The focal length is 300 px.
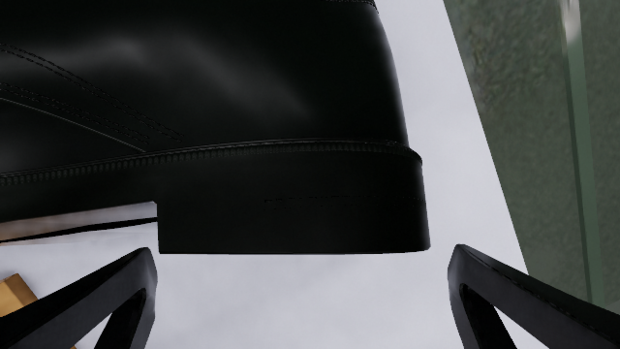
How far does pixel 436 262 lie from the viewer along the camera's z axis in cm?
20.3

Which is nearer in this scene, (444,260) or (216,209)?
(216,209)

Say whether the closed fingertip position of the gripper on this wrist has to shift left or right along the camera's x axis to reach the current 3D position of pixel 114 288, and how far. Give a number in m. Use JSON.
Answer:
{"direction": "left", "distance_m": 0.046}

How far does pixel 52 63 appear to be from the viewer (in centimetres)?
7.7

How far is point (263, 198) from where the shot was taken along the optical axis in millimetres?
73

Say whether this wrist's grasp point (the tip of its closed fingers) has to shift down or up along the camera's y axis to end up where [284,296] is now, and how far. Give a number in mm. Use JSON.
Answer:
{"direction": "down", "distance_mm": 51}

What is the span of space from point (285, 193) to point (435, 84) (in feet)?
0.466

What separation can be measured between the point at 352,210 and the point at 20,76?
0.299 feet

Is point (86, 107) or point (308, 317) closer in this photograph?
point (86, 107)

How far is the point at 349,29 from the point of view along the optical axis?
0.095 meters

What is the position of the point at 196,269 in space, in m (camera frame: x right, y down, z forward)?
(-0.070, 0.058, 0.185)

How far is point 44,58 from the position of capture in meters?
0.077

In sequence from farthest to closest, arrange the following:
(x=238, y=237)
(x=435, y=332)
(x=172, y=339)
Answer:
1. (x=435, y=332)
2. (x=172, y=339)
3. (x=238, y=237)

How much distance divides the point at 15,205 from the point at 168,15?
0.210 ft

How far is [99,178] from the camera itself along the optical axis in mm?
77

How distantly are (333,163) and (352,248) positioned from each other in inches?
0.83

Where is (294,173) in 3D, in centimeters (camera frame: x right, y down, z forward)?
(-0.4, 0.0, 7.4)

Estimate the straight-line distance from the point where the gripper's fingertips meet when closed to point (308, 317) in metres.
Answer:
0.124

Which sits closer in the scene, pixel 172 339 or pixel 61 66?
pixel 61 66

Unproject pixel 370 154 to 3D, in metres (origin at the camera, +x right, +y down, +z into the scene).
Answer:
(0.016, -0.005, 0.078)

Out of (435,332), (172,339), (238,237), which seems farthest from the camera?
(435,332)

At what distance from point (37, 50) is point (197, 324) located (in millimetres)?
173

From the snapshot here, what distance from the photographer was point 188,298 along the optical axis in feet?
0.619

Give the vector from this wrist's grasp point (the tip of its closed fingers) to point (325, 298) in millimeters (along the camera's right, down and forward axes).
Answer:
(12, 53, 103)

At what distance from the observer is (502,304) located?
74 millimetres

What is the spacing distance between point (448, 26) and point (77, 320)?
20.1 centimetres

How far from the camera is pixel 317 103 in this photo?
3.18 inches
